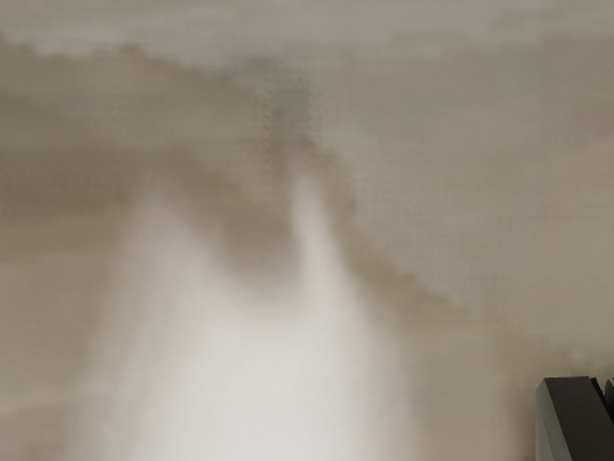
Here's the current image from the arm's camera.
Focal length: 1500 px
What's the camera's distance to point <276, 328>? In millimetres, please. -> Point <276, 328> sits about 194 millimetres away.
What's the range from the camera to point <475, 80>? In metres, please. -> I'd say 0.223 metres.
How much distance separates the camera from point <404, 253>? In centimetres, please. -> About 20.1 centimetres.
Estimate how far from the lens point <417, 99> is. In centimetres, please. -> Point <417, 99> sits about 22.0 centimetres away.
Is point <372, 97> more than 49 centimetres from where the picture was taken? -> no
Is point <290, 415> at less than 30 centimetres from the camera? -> yes
